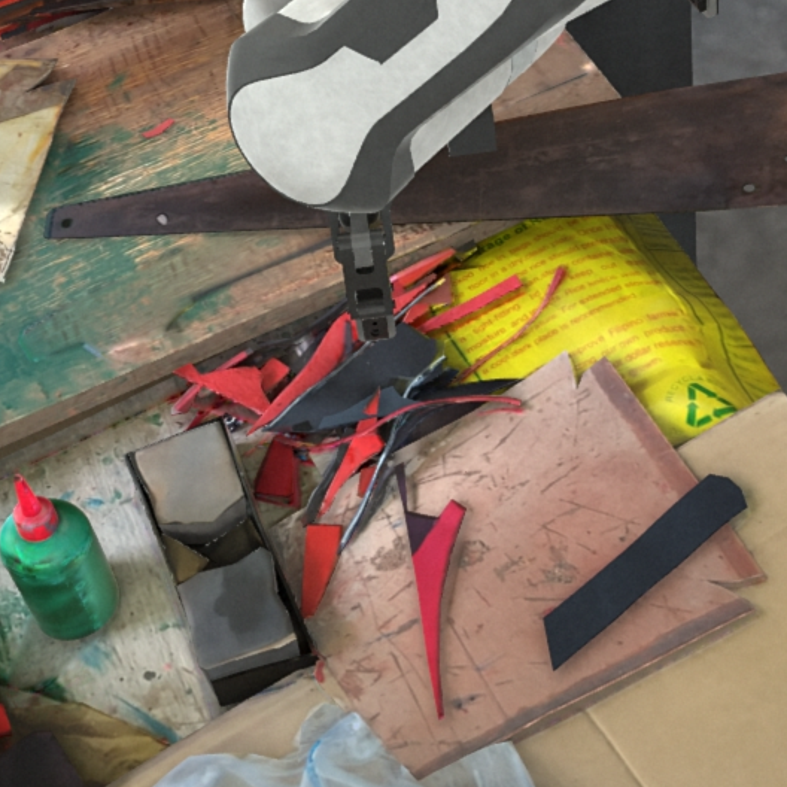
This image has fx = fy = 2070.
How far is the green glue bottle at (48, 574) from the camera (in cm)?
120.2
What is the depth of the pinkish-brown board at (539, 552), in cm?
124.6
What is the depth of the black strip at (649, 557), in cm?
128.0
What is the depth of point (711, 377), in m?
1.329
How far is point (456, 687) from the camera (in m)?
1.187
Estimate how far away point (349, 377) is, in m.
1.331
